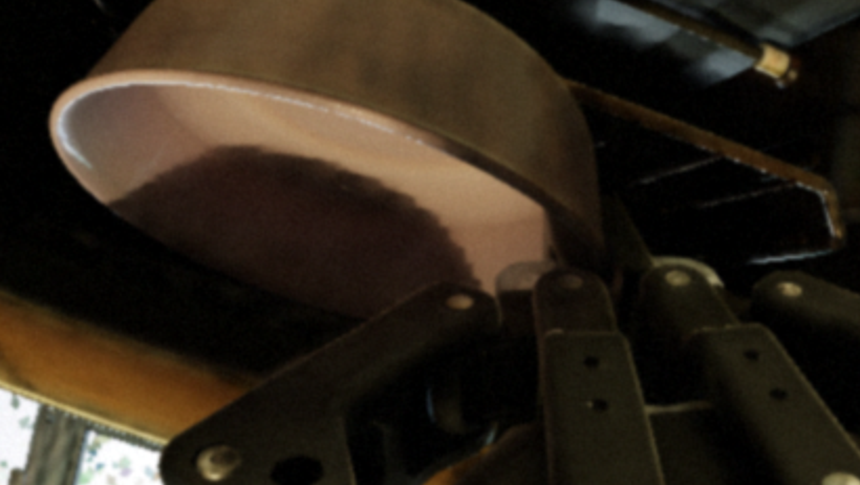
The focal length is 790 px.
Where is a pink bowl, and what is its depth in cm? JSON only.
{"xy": [294, 152], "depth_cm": 20.6}
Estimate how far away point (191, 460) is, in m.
0.083
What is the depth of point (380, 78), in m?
0.110
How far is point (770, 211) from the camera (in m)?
0.273
